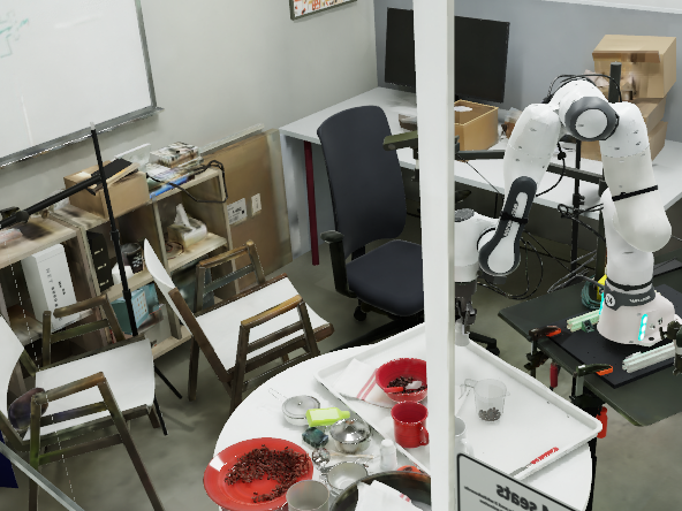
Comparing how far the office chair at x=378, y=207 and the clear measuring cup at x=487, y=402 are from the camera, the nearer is the clear measuring cup.
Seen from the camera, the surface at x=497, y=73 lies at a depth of 13.1 ft.
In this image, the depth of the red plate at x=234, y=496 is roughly 6.6 ft.
